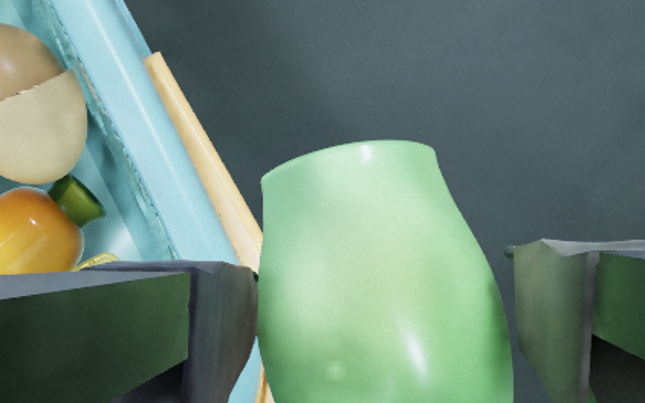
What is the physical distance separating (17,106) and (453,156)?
0.153m

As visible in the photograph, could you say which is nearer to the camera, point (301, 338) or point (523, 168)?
point (301, 338)

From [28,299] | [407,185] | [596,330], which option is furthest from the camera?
[407,185]

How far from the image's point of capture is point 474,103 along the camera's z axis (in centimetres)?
30.9

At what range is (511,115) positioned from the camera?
30.9cm

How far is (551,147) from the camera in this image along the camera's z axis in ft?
1.008

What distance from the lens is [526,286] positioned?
0.103 m

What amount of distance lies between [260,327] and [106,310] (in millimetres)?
50

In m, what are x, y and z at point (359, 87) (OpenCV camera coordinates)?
(0.014, -0.043, 0.310)

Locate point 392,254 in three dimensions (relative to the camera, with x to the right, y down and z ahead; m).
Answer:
(0.009, 0.007, 0.107)

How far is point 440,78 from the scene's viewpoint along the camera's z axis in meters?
0.310

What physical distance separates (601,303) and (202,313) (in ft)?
0.138

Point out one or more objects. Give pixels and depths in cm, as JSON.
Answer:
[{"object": "toy egg", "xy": [11, 51], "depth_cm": 25.4}]

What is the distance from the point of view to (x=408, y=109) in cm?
30.9

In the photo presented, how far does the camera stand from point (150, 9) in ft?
1.029

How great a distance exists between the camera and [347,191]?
0.113 m

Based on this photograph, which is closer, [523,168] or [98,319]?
[98,319]

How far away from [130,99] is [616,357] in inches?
4.65
